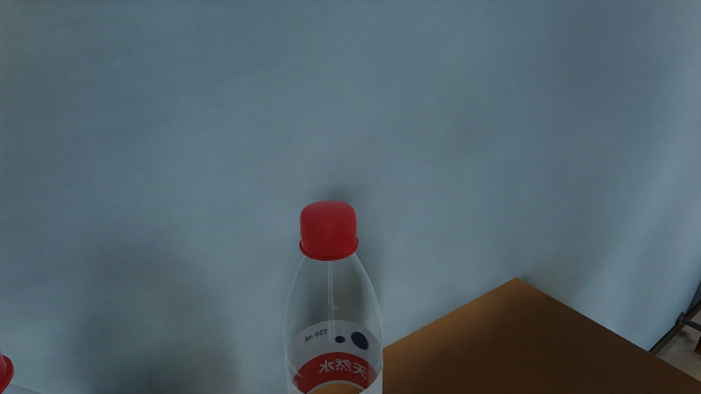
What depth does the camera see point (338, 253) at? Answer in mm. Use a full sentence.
From the lens, point (338, 253) is about 179 millimetres away.
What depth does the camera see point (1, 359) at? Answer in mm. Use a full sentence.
From the lens, point (1, 359) is about 115 millimetres away.
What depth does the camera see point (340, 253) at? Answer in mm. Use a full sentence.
From the lens, point (340, 253) is about 180 millimetres away.
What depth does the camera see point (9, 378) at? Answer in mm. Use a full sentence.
From the lens, point (9, 378) is about 115 millimetres away.
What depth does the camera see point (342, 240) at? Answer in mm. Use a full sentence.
From the lens, point (342, 240) is about 177 millimetres away.
